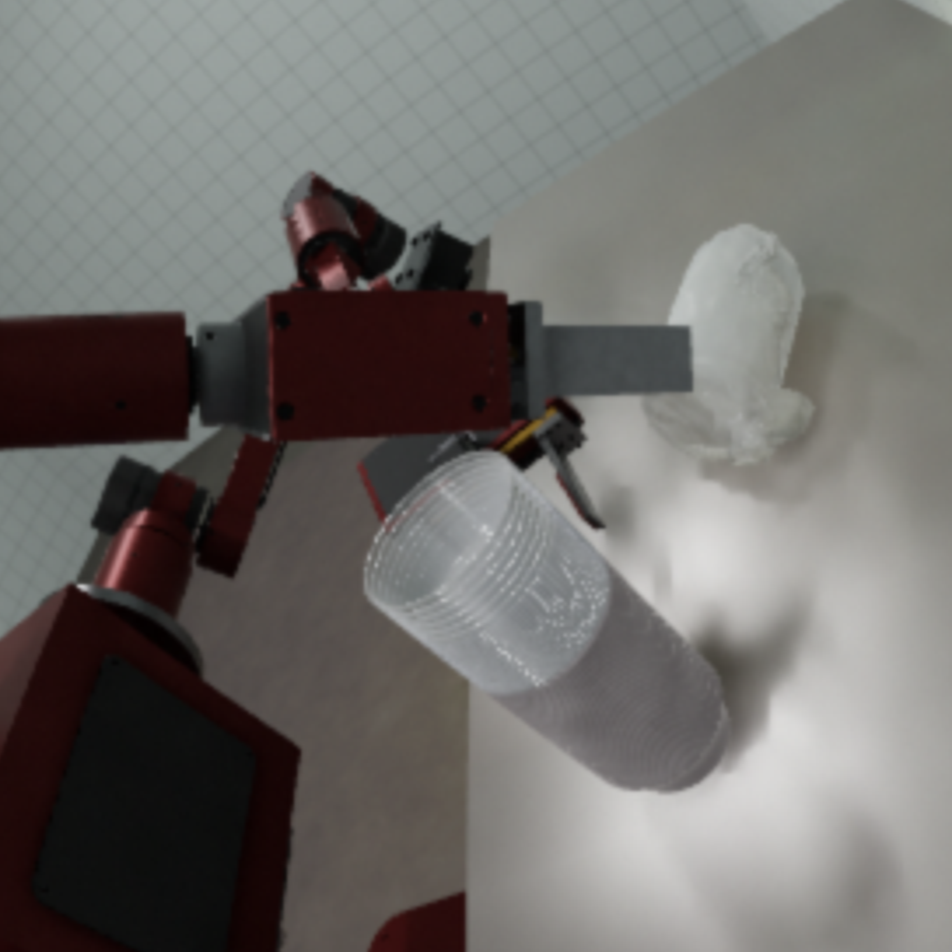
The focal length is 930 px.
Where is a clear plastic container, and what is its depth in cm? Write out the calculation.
Position in the image: (435, 530)
Opposite edges: (373, 601), (510, 463)
Apparent span = √((510 − 373)² + (601 − 463)²) = 194 px
True span ≈ 10.7 cm
Distance = focal length × true span / apparent span = 930 × 10.7 / 194 = 51.3 cm
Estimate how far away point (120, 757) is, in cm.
61.4
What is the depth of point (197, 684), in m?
0.74
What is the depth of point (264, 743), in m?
0.77
